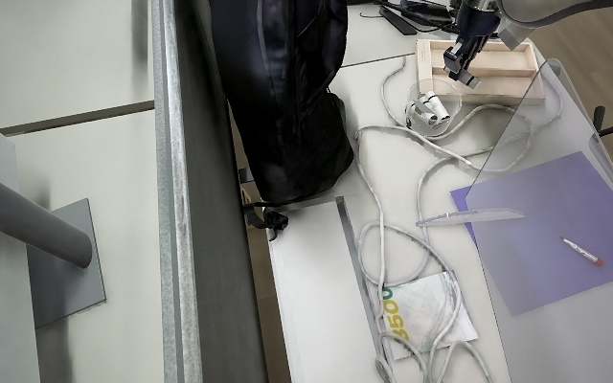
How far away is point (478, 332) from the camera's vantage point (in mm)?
662

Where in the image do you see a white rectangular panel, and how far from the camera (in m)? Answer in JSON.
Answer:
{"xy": [309, 260], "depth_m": 0.731}

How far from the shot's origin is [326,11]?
1.665 feet

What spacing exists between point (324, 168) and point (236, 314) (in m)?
0.349

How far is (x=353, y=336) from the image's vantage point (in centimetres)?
66.6

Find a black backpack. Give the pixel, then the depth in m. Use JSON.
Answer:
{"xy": [287, 133], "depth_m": 0.571}

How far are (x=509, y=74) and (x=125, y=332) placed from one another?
3.307 ft

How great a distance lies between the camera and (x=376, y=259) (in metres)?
0.728

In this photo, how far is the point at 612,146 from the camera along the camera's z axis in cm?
165.3

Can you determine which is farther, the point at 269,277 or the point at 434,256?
the point at 269,277

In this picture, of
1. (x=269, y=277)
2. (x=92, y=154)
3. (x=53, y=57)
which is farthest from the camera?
(x=269, y=277)

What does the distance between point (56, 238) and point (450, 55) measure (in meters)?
0.775

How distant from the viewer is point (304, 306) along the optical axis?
69.2 centimetres

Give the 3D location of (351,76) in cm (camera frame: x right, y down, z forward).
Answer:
(11.4, -28.9, 94.3)

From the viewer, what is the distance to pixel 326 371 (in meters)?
0.642

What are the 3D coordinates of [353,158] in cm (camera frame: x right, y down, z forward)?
(10.5, -7.3, 83.3)

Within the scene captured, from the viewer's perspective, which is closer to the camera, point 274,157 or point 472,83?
point 274,157

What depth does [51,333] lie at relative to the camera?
68.8 cm

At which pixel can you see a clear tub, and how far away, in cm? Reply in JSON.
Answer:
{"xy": [450, 96], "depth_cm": 84.2}

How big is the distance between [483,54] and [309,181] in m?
0.600
